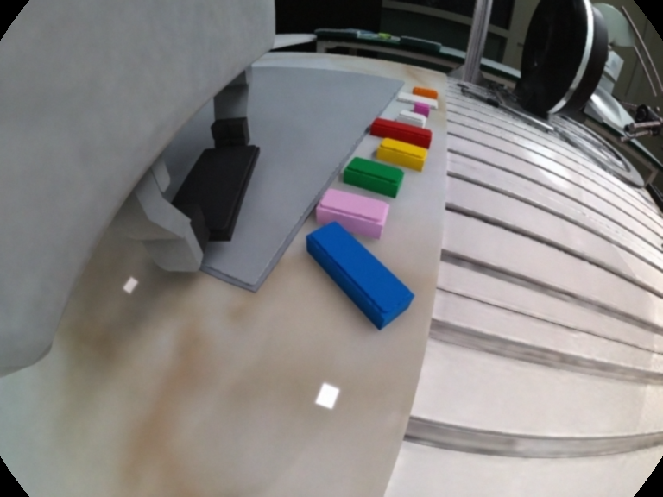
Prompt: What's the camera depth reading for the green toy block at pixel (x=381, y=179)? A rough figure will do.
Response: Roughly 14 centimetres from the viewpoint.

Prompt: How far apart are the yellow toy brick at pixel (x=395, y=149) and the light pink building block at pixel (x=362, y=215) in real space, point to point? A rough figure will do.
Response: Straight line: 7 centimetres.

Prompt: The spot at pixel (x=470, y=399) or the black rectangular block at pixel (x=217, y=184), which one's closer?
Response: The spot at pixel (x=470, y=399) is the nearer one.

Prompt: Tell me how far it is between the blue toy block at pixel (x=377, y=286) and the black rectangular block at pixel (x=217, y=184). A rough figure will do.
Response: Close to 8 centimetres.

